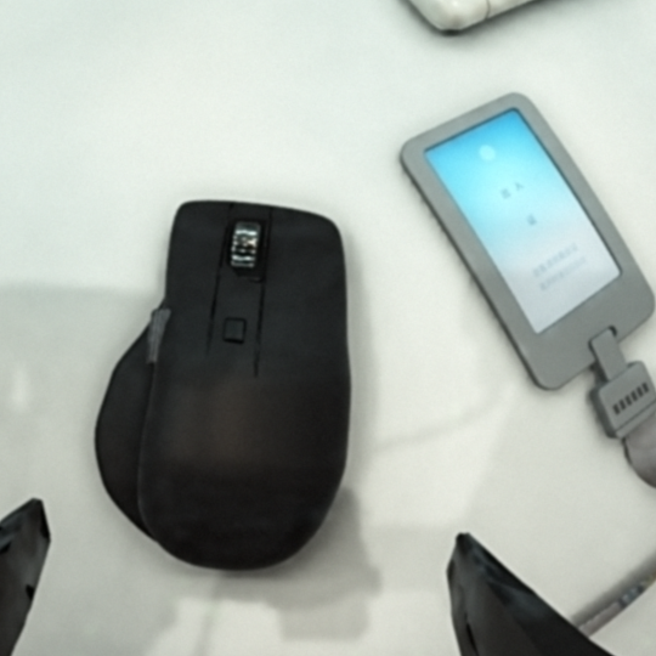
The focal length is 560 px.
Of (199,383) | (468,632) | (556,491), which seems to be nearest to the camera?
(468,632)

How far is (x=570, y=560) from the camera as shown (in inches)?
7.64

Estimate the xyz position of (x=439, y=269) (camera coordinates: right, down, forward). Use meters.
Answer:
(0.042, -0.022, 0.206)

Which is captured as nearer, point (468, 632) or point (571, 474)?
point (468, 632)

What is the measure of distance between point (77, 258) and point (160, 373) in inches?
3.01

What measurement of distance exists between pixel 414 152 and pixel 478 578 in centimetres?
16.1

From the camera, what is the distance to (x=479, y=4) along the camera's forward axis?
20.7 centimetres

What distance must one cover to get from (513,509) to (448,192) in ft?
0.404

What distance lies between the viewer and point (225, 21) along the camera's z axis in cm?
21.5

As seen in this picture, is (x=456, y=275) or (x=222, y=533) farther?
(x=456, y=275)

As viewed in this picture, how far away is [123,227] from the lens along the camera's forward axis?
198mm

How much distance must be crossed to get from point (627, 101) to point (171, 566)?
0.931ft

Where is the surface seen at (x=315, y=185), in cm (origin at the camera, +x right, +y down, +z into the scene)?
(-0.5, -5.4, 20.7)

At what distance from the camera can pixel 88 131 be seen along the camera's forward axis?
202 mm

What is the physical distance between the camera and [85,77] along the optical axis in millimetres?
206

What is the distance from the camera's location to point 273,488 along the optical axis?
0.493ft

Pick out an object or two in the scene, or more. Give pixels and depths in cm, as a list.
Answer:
- grey lanyard [571, 316]: 20.3 cm

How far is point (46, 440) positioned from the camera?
183 millimetres
